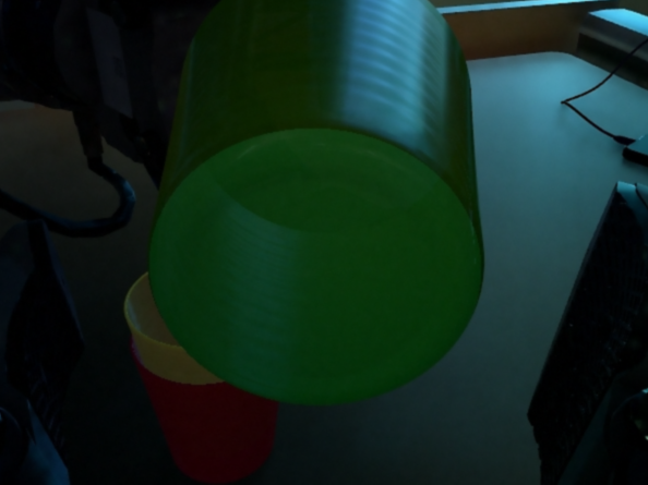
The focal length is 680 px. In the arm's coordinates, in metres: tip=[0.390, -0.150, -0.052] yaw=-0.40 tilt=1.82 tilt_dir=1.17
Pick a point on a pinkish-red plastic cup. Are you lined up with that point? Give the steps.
Pinkish-red plastic cup: pixel (234, 444)
Spot straight below the gripper: (322, 339)
Offset right in the picture ≈ -0.047 m
Offset up in the picture ≈ 0.120 m (measured parallel to the ground, though from here the point appears below the landing spot)
Picture right, in the arm's axes = (cos(yaw), sin(yaw)) = (cos(-0.40), sin(-0.40)) = (0.921, -0.389)
Picture up, in the arm's axes = (-sin(yaw), cos(yaw)) = (0.389, 0.921)
Move = offset right * picture right + offset up * picture up = -0.047 * (0.921, -0.389) + 0.120 * (0.389, 0.921) = (0.003, 0.129) m
New position = tip + move = (0.390, -0.150) + (0.003, 0.129) = (0.393, -0.021) m
Length of the move = sqrt(0.003^2 + 0.129^2) = 0.129 m
Lined up (within 0.02 m)? 0.129 >= 0.02, so no
